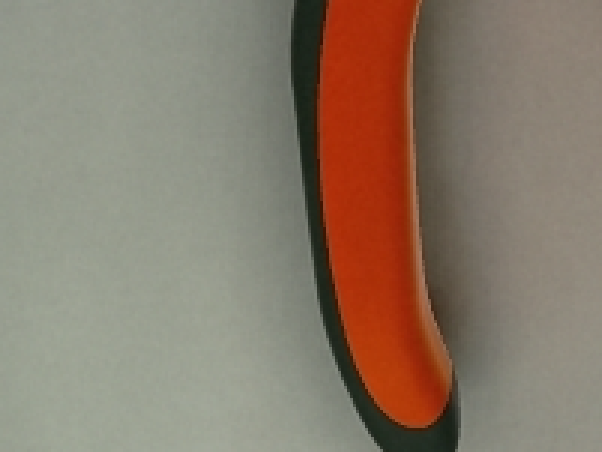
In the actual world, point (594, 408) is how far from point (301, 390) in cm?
3.3 centimetres.
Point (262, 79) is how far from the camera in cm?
21.6 centimetres.
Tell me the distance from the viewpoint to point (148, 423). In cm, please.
23.0 centimetres.
